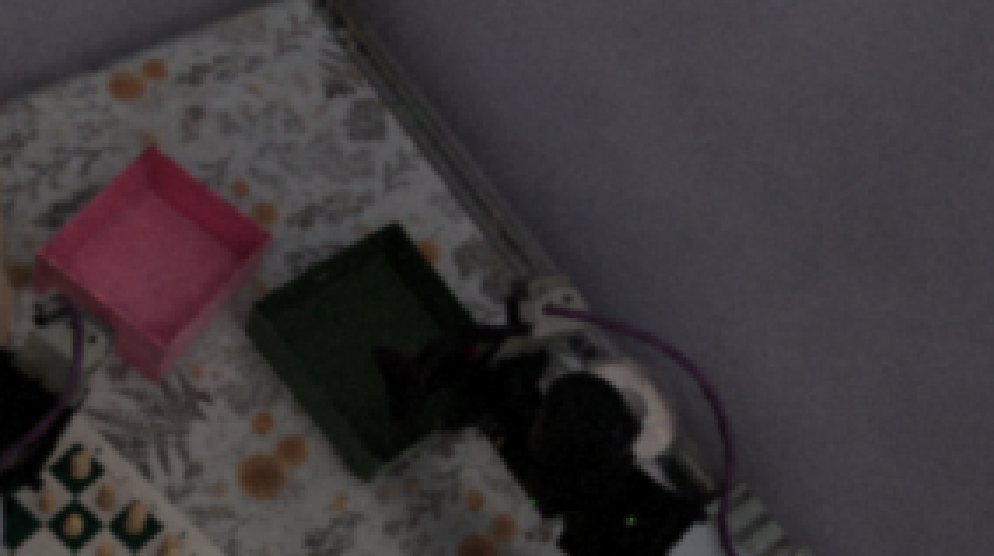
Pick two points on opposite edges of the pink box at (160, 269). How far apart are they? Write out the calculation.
Physical span ≈ 16.1 cm
Edges: (82, 210), (219, 314)
Span in pixels = √((219 - 82)² + (314 - 210)²) = 172 px
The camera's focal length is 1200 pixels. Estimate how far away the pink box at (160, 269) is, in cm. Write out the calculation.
Distance = focal length · physical span / span in pixels = 1200 · 16.1 / 172 = 112.3 cm
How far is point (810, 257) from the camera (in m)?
1.092
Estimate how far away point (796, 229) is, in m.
1.090
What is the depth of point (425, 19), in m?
1.369
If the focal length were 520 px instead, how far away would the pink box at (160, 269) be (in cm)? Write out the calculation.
Distance = focal length · physical span / span in pixels = 520 · 16.1 / 172 = 48.7 cm
